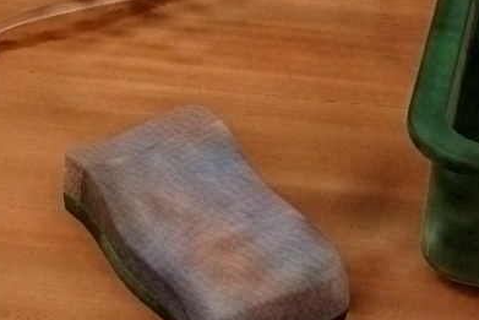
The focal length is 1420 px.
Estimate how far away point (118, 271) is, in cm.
57.1
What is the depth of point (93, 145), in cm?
58.5
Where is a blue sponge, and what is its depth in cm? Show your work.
Position in the image: (188, 240)
Opposite edges: (133, 295), (268, 186)
Span in the image = sqrt((268 - 133)**2 + (295 - 186)**2) = 174 px
True span ~ 6.9 cm
Distance = focal length * true span / span in the image = 1420 * 6.9 / 174 = 56.3 cm
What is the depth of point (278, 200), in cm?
56.2
